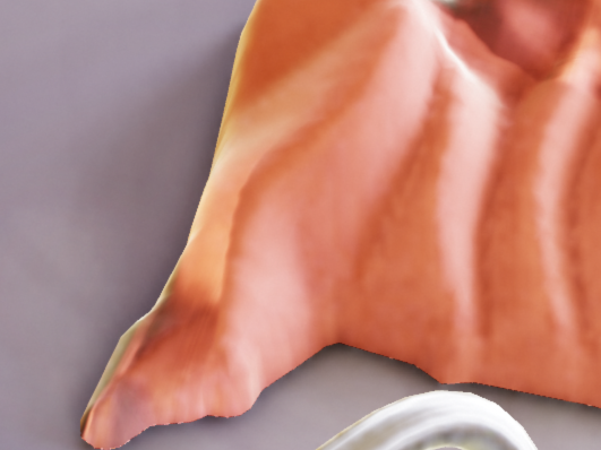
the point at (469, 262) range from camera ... 526 millimetres
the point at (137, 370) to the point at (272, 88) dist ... 89 millimetres
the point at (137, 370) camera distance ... 514 millimetres
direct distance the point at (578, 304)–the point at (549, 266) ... 12 millimetres
